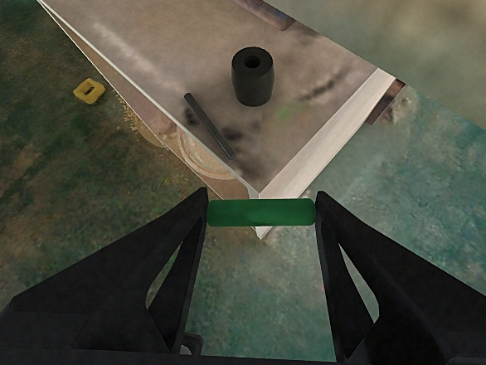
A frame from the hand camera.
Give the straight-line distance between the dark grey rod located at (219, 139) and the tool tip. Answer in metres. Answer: 0.15 m
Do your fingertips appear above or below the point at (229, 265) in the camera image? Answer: above
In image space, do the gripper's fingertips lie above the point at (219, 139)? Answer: no
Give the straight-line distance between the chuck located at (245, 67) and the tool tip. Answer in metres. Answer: 0.18 m
